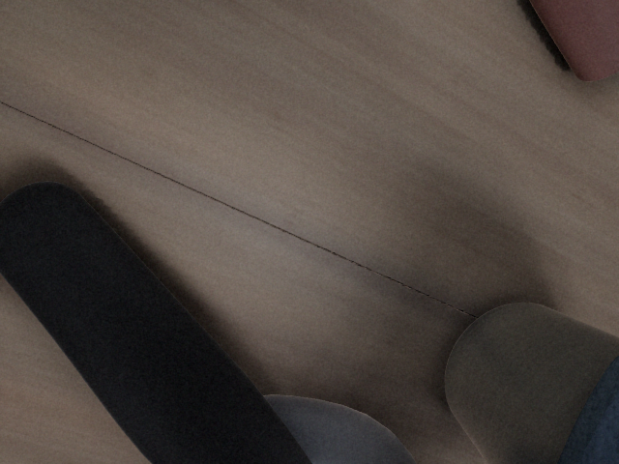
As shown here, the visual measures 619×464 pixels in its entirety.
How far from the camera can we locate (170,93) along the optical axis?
0.176 metres

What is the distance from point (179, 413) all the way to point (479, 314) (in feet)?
0.376

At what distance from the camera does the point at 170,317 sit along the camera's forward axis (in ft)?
0.526

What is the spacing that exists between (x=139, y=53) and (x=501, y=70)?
111mm

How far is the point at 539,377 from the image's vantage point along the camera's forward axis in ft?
0.581

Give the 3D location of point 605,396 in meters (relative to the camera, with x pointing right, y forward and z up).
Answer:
(0.067, 0.142, -0.037)

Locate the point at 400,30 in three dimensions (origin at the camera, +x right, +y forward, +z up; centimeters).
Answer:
(2.7, 18.9, 6.0)

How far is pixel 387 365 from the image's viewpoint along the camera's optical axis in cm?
21.7

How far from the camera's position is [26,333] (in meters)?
0.182

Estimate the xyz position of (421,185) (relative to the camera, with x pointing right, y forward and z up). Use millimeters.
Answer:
(36, 203, 15)

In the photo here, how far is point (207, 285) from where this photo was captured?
19.3cm

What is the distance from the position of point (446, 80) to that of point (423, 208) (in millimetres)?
41

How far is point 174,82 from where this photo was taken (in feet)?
0.575

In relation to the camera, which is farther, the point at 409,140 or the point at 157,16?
the point at 409,140

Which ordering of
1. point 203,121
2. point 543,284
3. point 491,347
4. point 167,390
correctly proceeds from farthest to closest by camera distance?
point 543,284 → point 491,347 → point 203,121 → point 167,390

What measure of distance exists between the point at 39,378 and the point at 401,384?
0.117 metres

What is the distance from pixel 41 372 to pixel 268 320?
0.226 ft

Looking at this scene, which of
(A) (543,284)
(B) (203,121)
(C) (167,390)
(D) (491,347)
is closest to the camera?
(C) (167,390)

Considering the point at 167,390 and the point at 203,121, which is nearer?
the point at 167,390

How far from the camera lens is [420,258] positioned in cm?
21.0

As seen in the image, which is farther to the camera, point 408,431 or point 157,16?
point 408,431

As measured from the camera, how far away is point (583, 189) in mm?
221

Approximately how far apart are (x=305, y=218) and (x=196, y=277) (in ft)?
0.123
